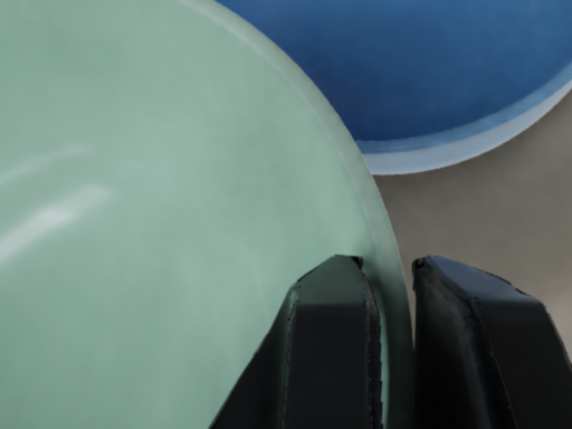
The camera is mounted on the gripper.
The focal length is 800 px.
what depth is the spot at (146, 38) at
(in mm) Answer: Looking through the camera, the spot at (146, 38) is about 130 millimeters away.
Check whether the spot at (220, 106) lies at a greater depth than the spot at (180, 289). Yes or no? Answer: No
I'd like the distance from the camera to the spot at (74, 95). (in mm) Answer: Seen from the camera, the spot at (74, 95) lies at a depth of 149 millimeters.
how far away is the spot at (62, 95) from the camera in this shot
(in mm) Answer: The spot at (62, 95) sits 149 millimeters from the camera.
